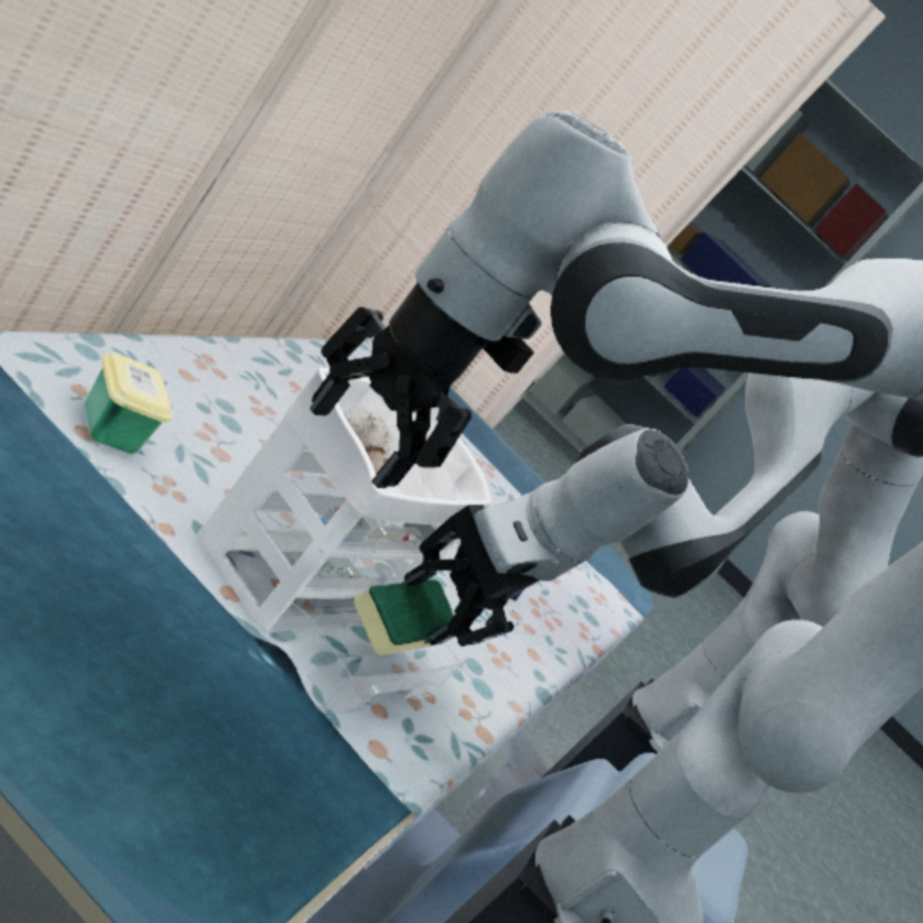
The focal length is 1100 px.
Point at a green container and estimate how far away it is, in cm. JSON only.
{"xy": [105, 414], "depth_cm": 120.5}
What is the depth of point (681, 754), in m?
1.13
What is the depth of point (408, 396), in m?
0.92
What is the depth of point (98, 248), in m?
1.63
